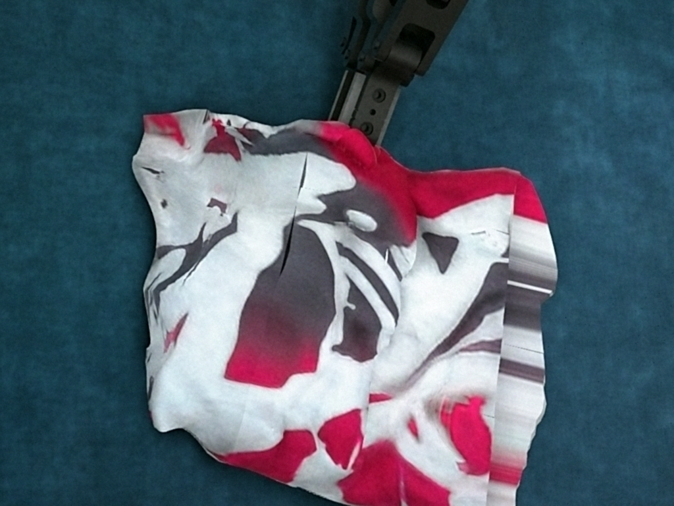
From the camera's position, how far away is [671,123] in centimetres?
66.3

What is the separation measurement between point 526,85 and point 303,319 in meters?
0.232

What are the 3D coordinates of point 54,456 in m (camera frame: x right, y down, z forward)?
(-0.120, 0.086, 0.472)

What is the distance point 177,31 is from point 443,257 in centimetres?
18.1

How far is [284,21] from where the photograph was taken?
0.586 metres

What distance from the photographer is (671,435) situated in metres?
0.591

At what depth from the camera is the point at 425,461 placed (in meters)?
0.467

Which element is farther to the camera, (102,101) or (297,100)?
(297,100)

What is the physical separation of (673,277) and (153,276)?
298 mm

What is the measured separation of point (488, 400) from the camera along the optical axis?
471mm

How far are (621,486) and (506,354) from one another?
0.120m

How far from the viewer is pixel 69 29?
0.539 meters

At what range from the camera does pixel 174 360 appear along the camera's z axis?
47.6 centimetres

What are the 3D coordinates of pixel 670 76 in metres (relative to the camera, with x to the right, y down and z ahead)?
(0.201, -0.106, 0.675)

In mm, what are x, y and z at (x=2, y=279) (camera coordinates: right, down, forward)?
(-146, 11, 488)

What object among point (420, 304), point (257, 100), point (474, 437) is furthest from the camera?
point (257, 100)

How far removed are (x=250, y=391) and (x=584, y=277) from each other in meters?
0.222

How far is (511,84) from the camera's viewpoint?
628 mm

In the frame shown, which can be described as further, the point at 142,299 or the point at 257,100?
the point at 257,100

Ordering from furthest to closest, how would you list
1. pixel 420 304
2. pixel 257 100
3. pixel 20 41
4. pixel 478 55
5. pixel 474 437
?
pixel 478 55
pixel 257 100
pixel 20 41
pixel 420 304
pixel 474 437

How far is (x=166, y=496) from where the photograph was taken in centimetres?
48.4

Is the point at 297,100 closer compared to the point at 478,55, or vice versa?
the point at 297,100

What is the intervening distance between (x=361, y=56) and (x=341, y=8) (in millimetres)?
105
